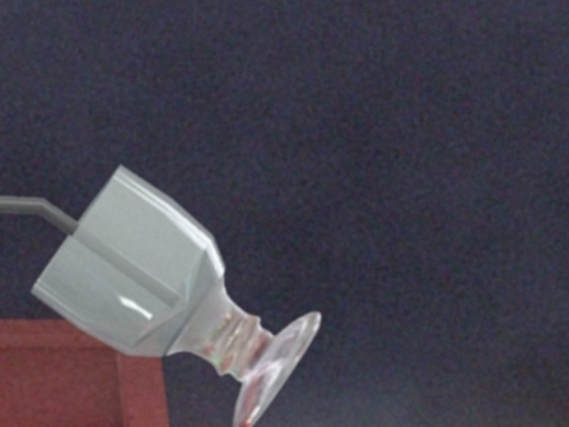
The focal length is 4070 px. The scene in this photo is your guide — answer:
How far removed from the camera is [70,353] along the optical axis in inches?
103.73

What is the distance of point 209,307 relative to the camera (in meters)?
1.950

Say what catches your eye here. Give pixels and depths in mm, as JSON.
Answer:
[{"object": "pale translucent container", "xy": [157, 274], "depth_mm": 1929}]

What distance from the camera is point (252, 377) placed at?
6.411 feet

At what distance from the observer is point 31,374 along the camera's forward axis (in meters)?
2.602

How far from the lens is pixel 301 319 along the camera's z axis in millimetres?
1964
